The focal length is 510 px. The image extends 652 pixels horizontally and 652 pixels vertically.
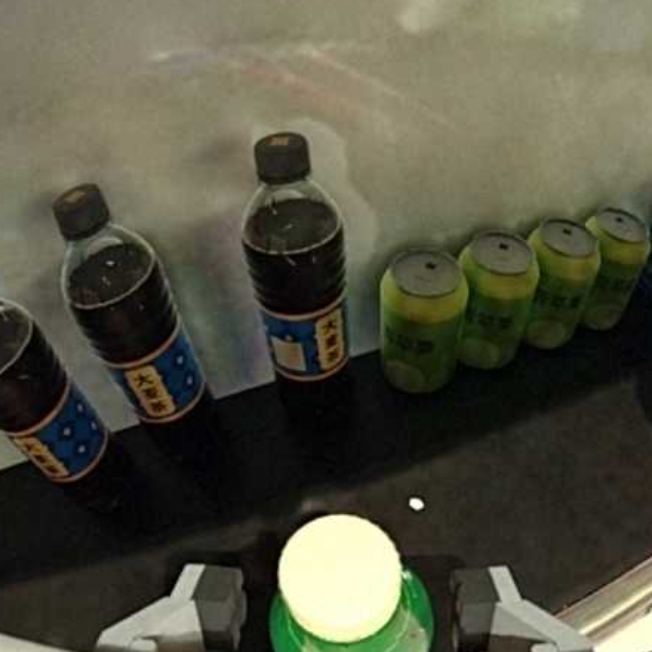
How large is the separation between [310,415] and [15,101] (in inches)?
11.92

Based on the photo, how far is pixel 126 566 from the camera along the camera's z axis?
1.107ft

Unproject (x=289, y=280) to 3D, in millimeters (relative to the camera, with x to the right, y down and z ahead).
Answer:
(-21, -26, 291)

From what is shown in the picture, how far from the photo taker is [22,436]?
0.272m

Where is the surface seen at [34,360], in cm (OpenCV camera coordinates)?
(-16.8, 1.6, 25.8)

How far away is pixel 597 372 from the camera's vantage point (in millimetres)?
427

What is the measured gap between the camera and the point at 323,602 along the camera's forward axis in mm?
103

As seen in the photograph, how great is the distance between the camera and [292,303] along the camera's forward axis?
304 millimetres

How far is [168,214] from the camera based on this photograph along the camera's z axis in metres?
0.308

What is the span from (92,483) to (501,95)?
15.80 inches

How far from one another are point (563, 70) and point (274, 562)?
0.419 m

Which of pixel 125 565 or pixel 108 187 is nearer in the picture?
pixel 108 187

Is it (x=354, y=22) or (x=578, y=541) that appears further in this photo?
(x=578, y=541)

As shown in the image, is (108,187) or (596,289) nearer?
(108,187)

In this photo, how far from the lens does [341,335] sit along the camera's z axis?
34.5 centimetres

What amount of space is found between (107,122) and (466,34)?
22.2 centimetres

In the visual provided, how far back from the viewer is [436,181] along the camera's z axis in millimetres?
356
